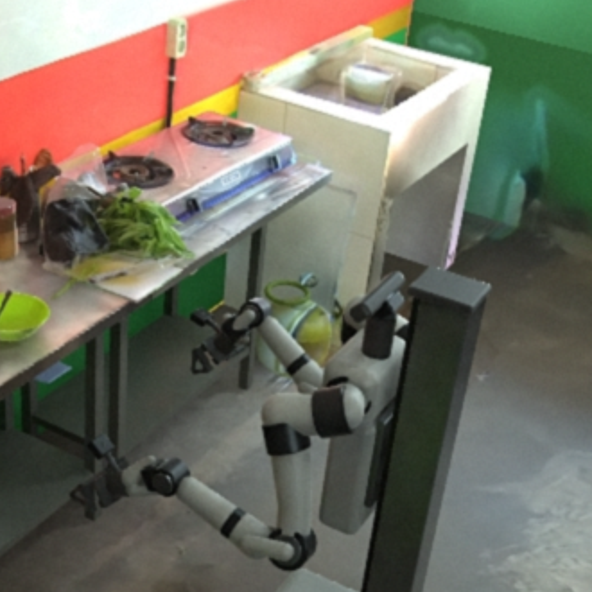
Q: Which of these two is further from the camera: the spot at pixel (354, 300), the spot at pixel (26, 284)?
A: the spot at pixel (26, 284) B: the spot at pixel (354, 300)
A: A
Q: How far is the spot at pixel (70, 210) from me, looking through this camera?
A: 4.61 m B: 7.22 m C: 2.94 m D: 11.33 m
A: C
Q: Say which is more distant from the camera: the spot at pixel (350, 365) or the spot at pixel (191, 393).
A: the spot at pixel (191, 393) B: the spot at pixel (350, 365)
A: A
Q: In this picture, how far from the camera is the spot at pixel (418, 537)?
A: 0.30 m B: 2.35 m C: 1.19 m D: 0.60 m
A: B
